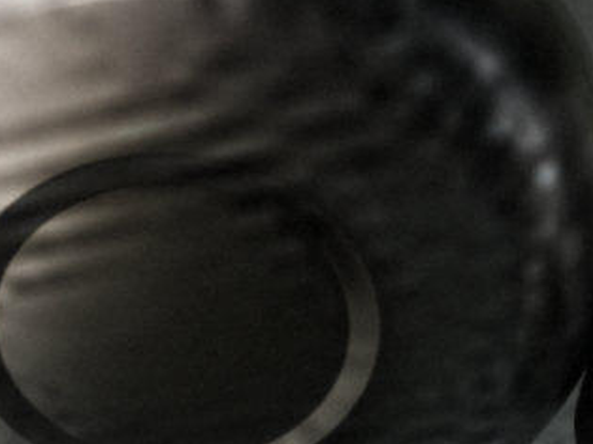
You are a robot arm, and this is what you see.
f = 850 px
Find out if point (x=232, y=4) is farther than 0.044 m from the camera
Yes.
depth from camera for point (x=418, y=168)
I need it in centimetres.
7.1
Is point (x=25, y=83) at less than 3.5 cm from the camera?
No.
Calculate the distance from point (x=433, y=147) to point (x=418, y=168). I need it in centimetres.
0.2
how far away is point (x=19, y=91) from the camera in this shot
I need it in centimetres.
6.5
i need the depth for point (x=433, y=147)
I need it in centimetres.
7.0
